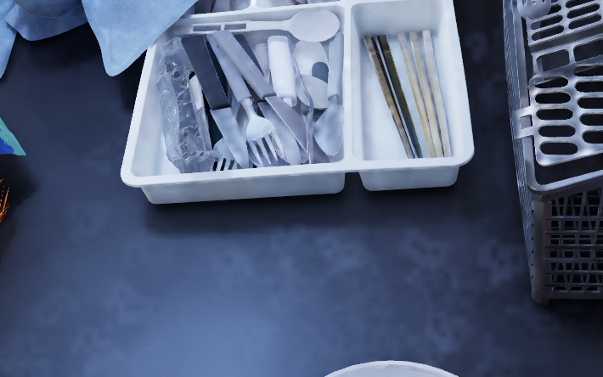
1. What's the distance to the point at x=73, y=360 from the camera position?
It's about 68.2 centimetres away.
2. Pick the nearer of the grey dishwasher cutlery basket at x=546, y=127 and the chopstick at x=431, y=109.
The closer one is the grey dishwasher cutlery basket.
3. Which is nearer to the camera, would you say: the metal fork at x=530, y=8 or the point at x=369, y=65?
That would be the metal fork at x=530, y=8.
4. Pick the farther one: the point at x=186, y=264 or the grey knife at x=219, y=38.
The grey knife at x=219, y=38, I'd say.
5. What's farther from the viewpoint: the point at x=566, y=191 or the grey fork at x=255, y=126?
That's the grey fork at x=255, y=126.
6. The point at x=284, y=19 vs the point at x=260, y=227: is the first one nearer the camera? Reply YES or NO.
NO.
7. Where along the depth axis is the clear plastic wrapper at x=179, y=146, counting from the camera?
Maybe 76.1 centimetres.
